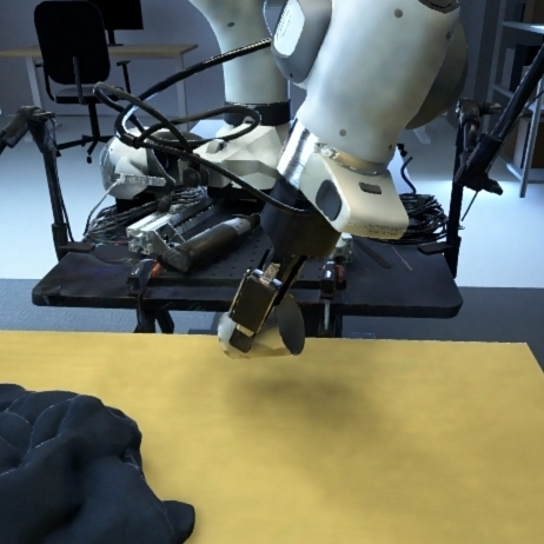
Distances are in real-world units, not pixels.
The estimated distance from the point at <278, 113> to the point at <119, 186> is 0.289m.
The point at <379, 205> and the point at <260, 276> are 0.119m apart.
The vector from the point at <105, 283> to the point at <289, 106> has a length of 0.425m.
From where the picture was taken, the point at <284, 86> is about 0.960m away.
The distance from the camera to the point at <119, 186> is 0.956m.
